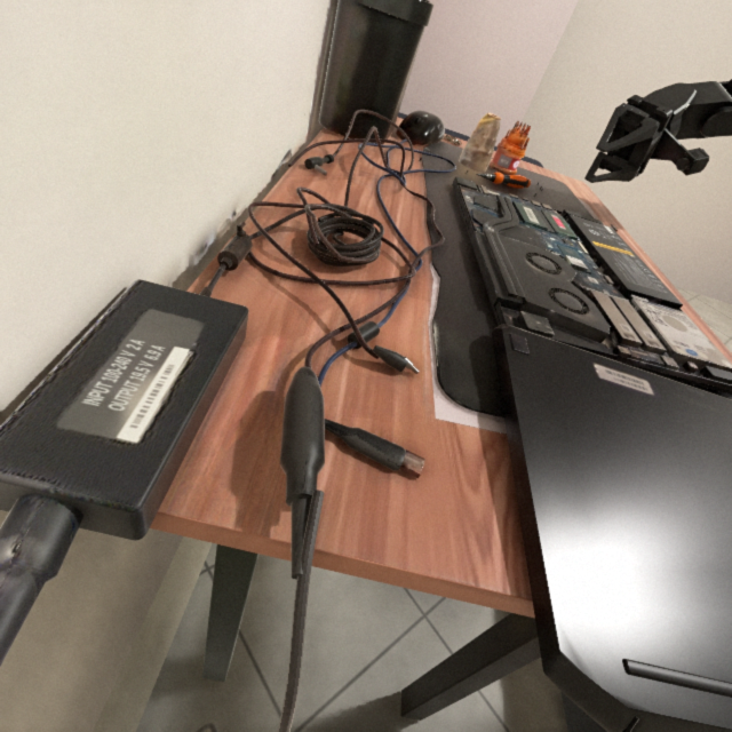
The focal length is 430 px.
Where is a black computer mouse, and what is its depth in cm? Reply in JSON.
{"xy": [432, 132], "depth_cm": 77.9}
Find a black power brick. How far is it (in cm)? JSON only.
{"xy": [126, 365], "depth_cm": 21.5}
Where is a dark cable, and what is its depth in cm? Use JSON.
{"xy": [411, 275], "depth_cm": 39.3}
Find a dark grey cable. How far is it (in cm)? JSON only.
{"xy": [315, 511], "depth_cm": 18.8}
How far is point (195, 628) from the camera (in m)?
0.86
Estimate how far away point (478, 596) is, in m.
0.22
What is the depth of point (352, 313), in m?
0.35
